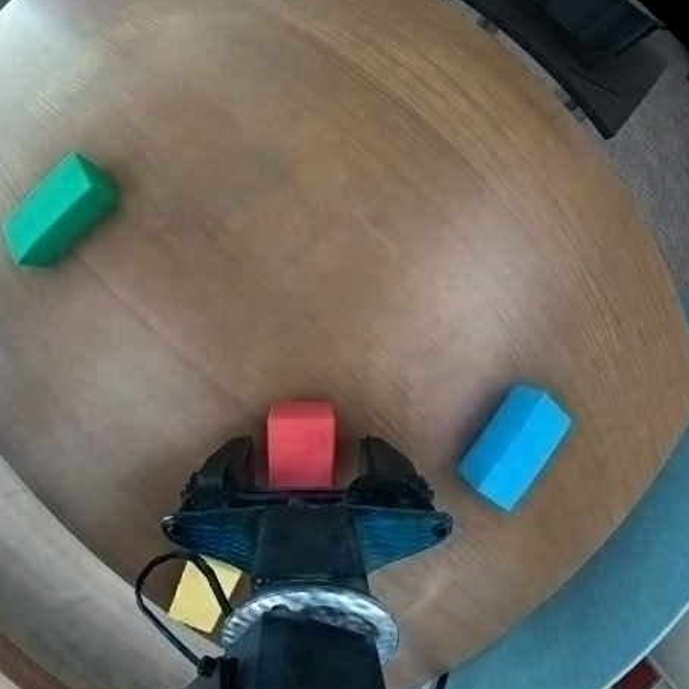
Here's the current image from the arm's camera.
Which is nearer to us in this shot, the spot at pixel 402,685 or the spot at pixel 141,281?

the spot at pixel 141,281

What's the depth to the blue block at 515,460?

0.159 meters

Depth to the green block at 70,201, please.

0.124 meters

